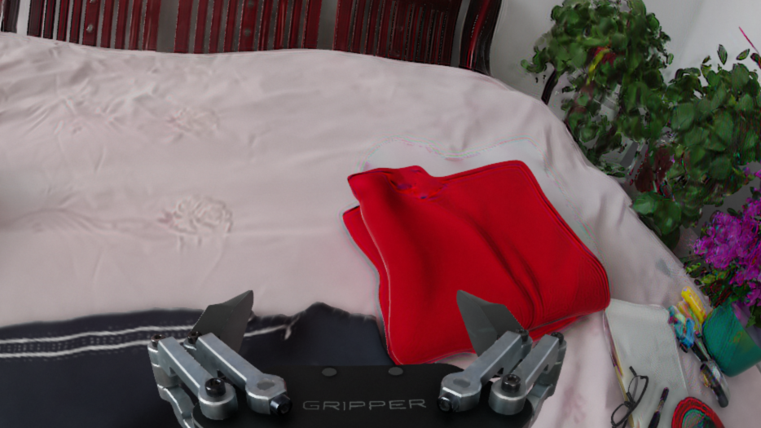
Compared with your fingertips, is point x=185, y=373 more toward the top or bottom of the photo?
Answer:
bottom
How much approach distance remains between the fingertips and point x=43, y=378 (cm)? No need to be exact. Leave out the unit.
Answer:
6
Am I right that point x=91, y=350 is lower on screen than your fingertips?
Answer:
yep
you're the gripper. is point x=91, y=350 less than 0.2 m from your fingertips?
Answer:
nope
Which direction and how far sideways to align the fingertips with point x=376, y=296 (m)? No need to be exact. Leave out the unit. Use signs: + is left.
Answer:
-0.04
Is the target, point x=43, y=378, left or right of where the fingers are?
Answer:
left
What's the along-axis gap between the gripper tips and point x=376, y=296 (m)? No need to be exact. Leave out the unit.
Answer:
0.27
